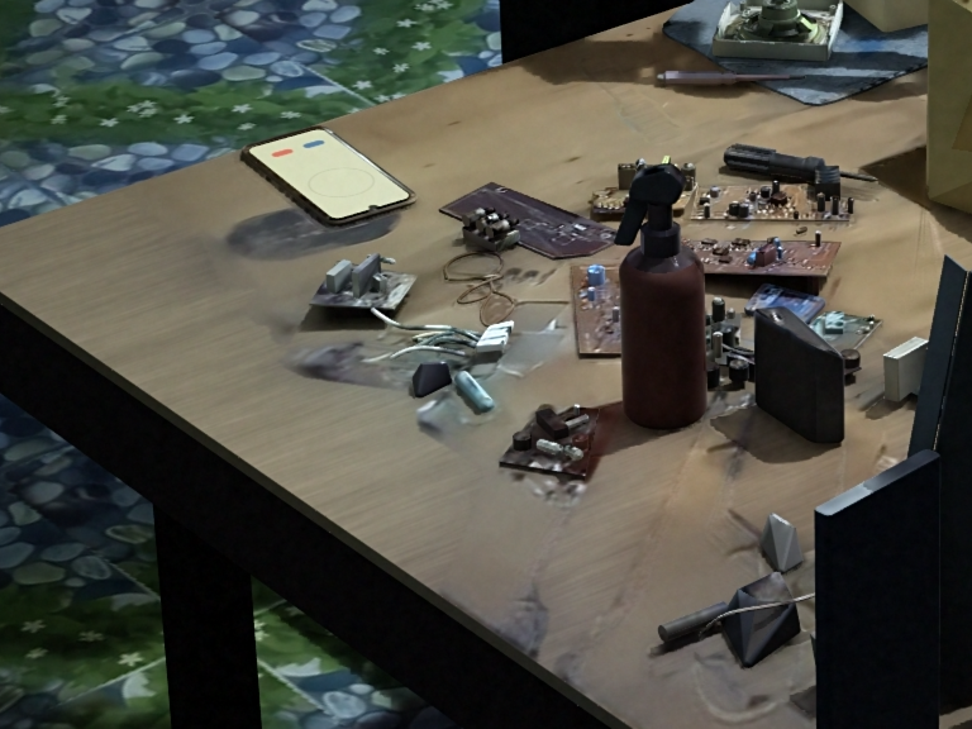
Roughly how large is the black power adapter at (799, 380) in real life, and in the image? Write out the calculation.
Physical span ≈ 8.3 cm
Endpoints: (799, 317), (799, 434)
Span in pixels = 434 - 317 = 117 px
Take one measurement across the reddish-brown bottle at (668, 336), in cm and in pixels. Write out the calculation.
Physical span ≈ 6.2 cm
Endpoints: (620, 338), (706, 336)
Span in pixels = √((706 - 620)² + (338 - 336)²) = 86 px
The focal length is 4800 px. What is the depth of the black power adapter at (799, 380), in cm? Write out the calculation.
Distance = focal length × physical span / span in pixels = 4800 × 8.3 / 117 = 340.5 cm
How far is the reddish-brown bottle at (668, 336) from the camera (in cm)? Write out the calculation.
Distance = focal length × physical span / span in pixels = 4800 × 6.2 / 86 = 346.0 cm
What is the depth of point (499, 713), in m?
3.26
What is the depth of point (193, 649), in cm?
385.2
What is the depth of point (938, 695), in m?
3.01
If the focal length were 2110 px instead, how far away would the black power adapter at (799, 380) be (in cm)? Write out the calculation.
Distance = focal length × physical span / span in pixels = 2110 × 8.3 / 117 = 149.7 cm
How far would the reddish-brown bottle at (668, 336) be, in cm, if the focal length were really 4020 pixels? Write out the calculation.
Distance = focal length × physical span / span in pixels = 4020 × 6.2 / 86 = 289.8 cm
